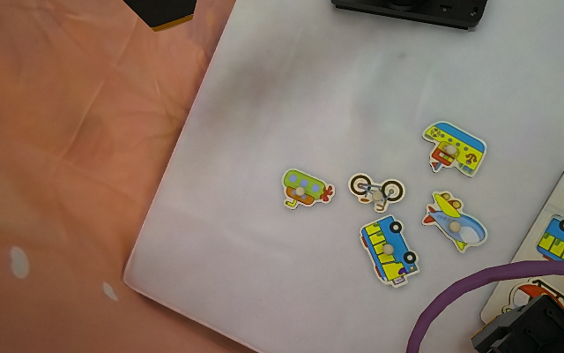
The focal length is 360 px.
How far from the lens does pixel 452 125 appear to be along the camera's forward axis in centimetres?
44.5

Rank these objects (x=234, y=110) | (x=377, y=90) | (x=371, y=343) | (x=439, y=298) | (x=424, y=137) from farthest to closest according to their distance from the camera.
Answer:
1. (x=234, y=110)
2. (x=377, y=90)
3. (x=424, y=137)
4. (x=371, y=343)
5. (x=439, y=298)

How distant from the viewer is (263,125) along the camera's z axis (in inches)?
20.15

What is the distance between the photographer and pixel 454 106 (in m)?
0.453

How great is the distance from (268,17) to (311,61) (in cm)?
10.5

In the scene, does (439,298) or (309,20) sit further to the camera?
(309,20)

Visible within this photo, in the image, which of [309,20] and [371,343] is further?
[309,20]

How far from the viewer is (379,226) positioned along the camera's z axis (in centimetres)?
44.1

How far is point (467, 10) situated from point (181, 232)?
1.558ft

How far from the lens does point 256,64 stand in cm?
53.6

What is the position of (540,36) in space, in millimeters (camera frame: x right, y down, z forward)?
(319, -172, 446)

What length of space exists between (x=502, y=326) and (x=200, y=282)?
1.143 feet

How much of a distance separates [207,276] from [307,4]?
0.416m

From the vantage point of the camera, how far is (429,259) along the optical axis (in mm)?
423

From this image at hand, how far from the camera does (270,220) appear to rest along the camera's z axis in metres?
0.480

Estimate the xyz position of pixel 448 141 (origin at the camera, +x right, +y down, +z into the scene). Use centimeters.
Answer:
(20.4, -4.3, 44.2)

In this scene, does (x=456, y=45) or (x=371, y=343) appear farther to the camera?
(x=456, y=45)

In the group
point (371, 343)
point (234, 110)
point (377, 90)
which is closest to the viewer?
point (371, 343)

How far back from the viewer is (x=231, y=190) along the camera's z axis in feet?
1.649

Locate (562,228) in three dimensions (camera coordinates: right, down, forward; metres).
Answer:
(0.306, 0.056, 0.394)

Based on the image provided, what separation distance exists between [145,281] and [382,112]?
39.6cm

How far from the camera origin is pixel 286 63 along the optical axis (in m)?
0.524

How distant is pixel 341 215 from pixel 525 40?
0.316 m
